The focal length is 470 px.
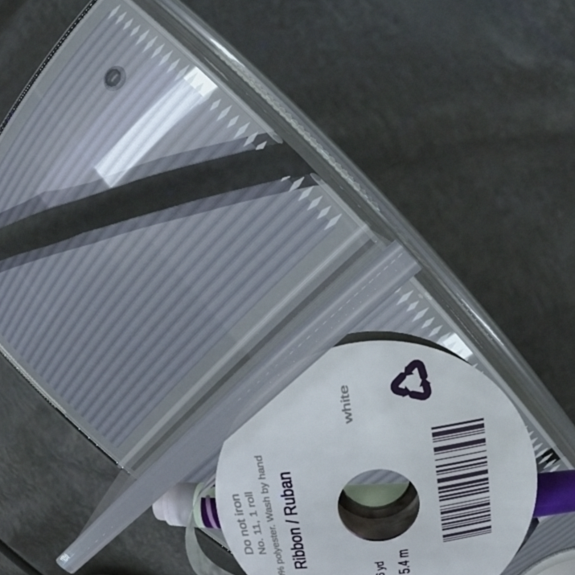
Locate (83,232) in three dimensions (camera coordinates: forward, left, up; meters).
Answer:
(0.125, 0.059, 0.017)

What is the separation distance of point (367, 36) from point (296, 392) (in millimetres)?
90

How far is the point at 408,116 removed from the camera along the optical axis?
0.108m

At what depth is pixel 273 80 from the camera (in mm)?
112

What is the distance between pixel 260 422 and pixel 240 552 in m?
0.037

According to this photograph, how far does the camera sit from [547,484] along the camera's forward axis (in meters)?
0.116

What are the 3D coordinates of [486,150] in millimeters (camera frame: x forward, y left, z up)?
(106, -49, 35)

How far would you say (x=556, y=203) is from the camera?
10.9cm

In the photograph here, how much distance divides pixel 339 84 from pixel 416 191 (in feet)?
0.110

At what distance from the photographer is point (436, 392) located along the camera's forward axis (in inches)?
3.96

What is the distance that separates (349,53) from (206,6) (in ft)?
0.133

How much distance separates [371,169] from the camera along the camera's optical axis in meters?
0.112

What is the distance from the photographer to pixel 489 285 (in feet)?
0.390

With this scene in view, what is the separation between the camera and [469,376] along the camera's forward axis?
0.100m
